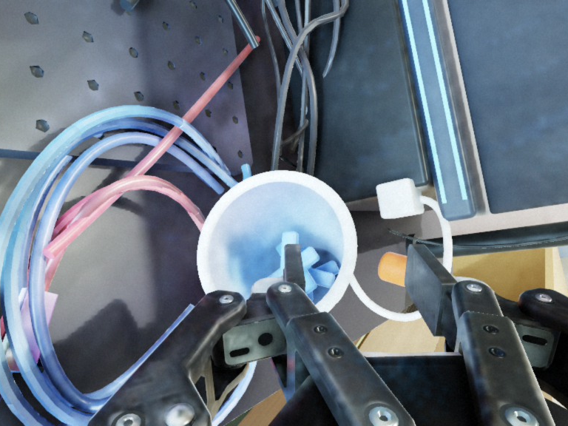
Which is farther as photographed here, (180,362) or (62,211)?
(62,211)

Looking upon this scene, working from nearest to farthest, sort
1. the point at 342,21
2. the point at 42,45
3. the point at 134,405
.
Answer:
the point at 134,405, the point at 42,45, the point at 342,21

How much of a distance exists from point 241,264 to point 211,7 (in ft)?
0.602

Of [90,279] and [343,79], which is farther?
[343,79]

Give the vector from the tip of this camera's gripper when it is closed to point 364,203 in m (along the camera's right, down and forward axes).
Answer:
(0.044, -0.030, 0.181)

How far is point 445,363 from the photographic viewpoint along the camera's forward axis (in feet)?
0.310

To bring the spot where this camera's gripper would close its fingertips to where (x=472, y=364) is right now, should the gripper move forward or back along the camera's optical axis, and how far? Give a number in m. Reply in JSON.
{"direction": "back", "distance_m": 0.087}

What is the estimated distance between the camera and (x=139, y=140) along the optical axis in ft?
0.656

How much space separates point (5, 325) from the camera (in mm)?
142

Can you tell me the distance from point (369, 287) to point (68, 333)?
31.1cm

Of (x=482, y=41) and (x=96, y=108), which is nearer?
(x=96, y=108)

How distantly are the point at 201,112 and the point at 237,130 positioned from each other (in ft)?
0.106

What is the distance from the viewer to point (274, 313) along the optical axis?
0.115 metres

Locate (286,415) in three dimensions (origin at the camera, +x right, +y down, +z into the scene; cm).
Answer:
(0.1, 4.2, 8.0)

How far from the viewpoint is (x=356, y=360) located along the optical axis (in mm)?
85

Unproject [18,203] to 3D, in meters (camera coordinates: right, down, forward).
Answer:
(-0.099, -0.003, 0.142)

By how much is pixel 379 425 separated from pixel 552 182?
25.7 centimetres

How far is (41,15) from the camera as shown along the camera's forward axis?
6.98 inches

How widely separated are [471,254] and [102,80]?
1.501 ft

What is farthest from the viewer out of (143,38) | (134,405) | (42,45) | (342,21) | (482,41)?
(342,21)

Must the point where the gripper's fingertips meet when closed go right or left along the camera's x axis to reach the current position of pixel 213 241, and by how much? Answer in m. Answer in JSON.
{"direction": "left", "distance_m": 0.071}

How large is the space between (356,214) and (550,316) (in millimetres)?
314

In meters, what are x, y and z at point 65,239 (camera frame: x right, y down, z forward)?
(-0.090, 0.011, 0.157)

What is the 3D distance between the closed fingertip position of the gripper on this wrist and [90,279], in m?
0.126

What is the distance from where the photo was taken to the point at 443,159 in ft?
0.923

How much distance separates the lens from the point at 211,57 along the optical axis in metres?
0.265

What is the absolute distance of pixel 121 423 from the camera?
0.074 m
